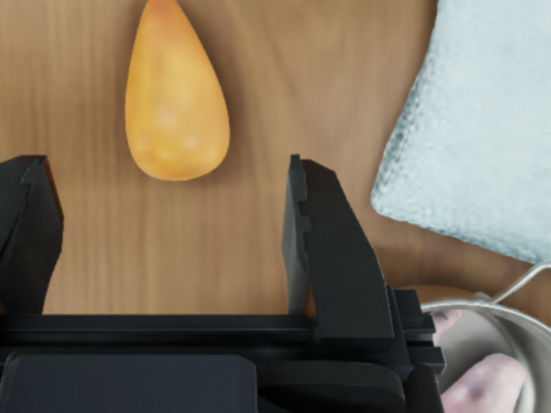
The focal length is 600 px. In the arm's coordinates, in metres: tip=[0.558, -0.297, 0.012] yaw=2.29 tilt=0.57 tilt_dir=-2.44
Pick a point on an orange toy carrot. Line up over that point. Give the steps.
Orange toy carrot: pixel (167, 59)
Going straight down, the gripper lands at: (182, 159)
Error right in the picture ≈ -0.004 m
Error up in the picture ≈ 0.029 m
Picture right, in the arm's axes = (cos(yaw), sin(yaw)) = (cos(2.29), sin(2.29)) = (-0.659, 0.752)
Picture up, in the arm's axes = (-sin(yaw), cos(yaw)) = (-0.752, -0.659)
Move = error right × picture right + error up × picture up = -0.004 × (-0.659, 0.752) + 0.029 × (-0.752, -0.659) = (-0.019, -0.022) m
Target = tip + move = (0.558, -0.297) + (-0.019, -0.022) = (0.539, -0.319) m
Length of the move = √((-0.019)² + (-0.022)²) = 0.029 m
Lined up already (within 0.02 m)? 0.029 ≥ 0.02, so no
